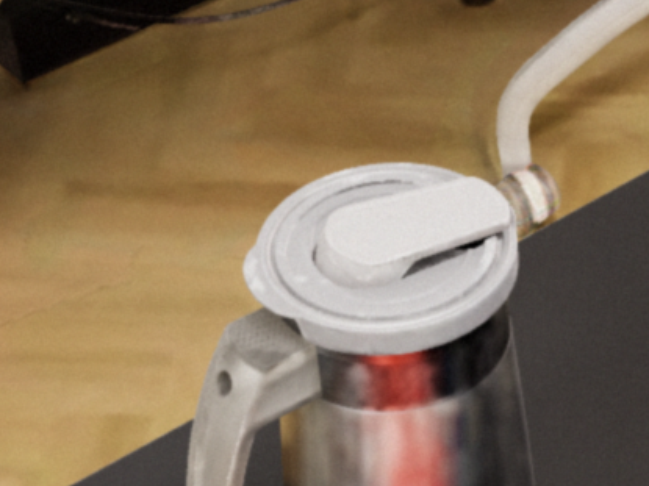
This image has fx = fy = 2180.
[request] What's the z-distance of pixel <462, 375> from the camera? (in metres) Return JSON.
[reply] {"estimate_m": 0.703}
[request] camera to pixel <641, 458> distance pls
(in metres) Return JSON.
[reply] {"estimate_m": 0.948}
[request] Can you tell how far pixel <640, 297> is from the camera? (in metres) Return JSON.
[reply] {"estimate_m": 1.032}
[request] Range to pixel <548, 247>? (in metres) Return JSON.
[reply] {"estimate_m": 1.067}
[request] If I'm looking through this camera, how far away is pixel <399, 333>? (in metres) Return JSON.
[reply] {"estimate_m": 0.678}
